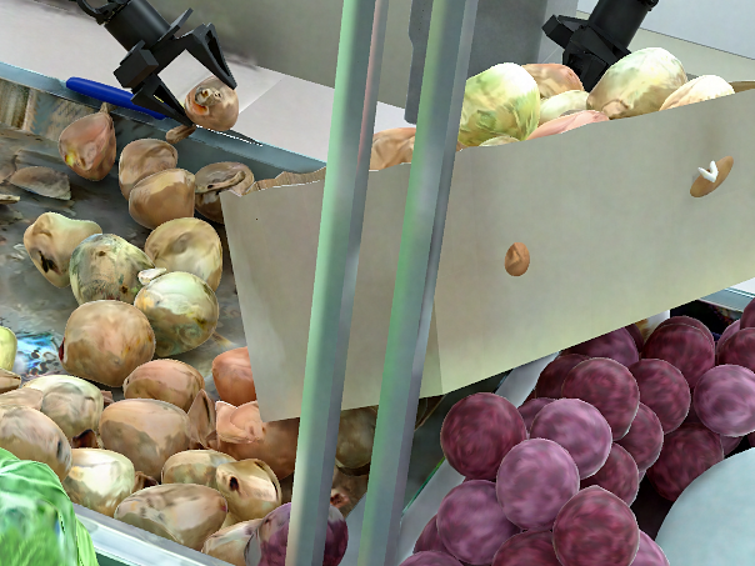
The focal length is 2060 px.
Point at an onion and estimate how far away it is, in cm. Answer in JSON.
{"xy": [200, 105], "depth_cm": 238.7}
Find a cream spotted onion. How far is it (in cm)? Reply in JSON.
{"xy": [174, 302], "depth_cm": 216.9}
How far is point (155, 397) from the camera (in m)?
2.080
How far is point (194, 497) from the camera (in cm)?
189.6
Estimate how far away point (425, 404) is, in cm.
211.1
